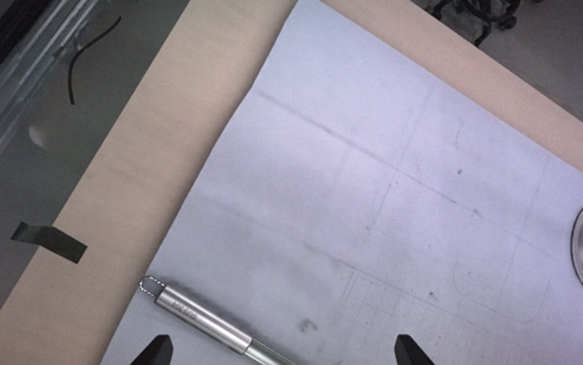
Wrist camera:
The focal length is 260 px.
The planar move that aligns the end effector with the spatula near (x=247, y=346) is 1.5 inches left and 5.9 inches down.
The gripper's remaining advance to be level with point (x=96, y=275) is 5.0 inches.
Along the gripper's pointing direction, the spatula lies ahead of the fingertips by 3.5 inches.
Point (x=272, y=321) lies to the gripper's left.
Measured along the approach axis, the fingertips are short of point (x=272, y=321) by 4.5 inches.
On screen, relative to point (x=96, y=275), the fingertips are lower.
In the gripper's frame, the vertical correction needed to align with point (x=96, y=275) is 3.8 inches down.
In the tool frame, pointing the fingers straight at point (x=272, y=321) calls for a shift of 0.6 inches left and 5.9 inches down.
